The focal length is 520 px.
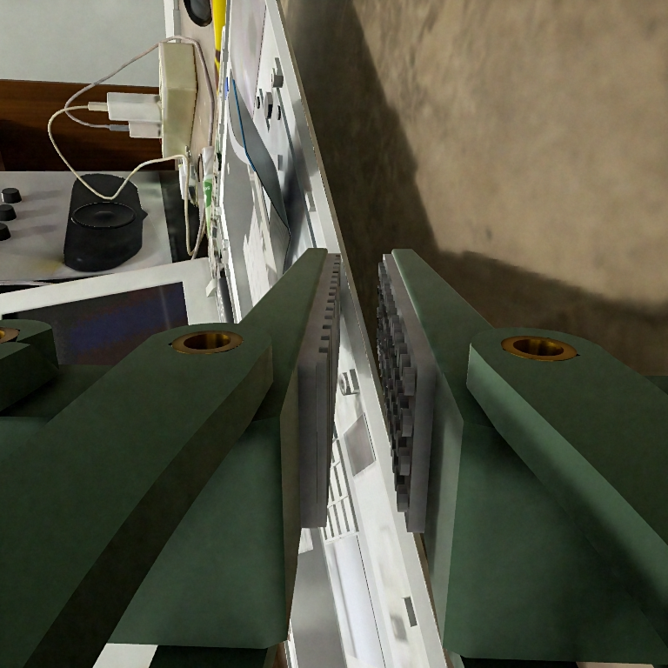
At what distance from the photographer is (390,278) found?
9.4 centimetres

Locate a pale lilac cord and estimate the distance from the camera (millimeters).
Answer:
[202, 56], 525 millimeters

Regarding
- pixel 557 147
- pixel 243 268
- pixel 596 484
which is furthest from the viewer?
pixel 243 268

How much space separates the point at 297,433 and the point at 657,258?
6.1 centimetres

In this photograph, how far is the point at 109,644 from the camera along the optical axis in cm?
30.2

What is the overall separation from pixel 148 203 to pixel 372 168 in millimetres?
629

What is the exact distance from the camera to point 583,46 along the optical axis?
0.087 metres

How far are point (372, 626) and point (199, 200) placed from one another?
1.964 feet

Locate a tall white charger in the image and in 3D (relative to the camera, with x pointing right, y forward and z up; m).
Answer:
[140,111], at (-0.249, 0.674, 0.286)

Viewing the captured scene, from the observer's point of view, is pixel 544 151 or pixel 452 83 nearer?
pixel 544 151

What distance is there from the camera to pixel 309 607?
0.196m

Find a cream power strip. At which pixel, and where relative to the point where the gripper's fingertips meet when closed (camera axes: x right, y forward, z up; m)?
(183, 70), offset (-0.178, 0.480, 0.294)

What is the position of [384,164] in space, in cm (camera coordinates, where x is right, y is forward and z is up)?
(1.6, 16.3, 5.3)

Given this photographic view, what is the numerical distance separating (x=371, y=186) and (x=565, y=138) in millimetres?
87

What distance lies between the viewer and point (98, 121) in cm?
108.5

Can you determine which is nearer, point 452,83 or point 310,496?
point 310,496

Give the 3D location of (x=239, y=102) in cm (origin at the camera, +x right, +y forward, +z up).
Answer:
(-2.4, 13.1, 5.8)

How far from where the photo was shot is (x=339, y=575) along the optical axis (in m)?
0.151

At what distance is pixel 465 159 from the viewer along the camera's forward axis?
0.122 meters

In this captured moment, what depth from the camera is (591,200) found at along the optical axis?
0.089m
